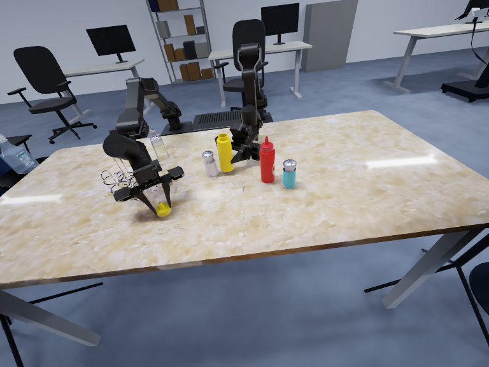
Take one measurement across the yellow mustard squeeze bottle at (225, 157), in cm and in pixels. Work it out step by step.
Actual size ≈ 13.1 cm
Endpoints: (222, 133), (227, 171)
Size in the image = √((227 - 222)² + (171 - 133)²) = 38 px
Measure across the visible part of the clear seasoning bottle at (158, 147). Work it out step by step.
Actual size ≈ 10.9 cm
Endpoints: (153, 134), (164, 160)
Size in the image = √((164 - 153)² + (160 - 134)²) = 28 px
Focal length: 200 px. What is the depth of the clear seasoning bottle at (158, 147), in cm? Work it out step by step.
Depth = focal length × actual size / size in the image = 200 × 10.9 / 28 = 77.9 cm
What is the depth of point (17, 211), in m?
0.66
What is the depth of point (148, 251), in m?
0.49
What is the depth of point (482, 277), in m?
1.03
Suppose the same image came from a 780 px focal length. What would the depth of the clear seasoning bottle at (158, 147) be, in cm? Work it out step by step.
Depth = focal length × actual size / size in the image = 780 × 10.9 / 28 = 303.6 cm
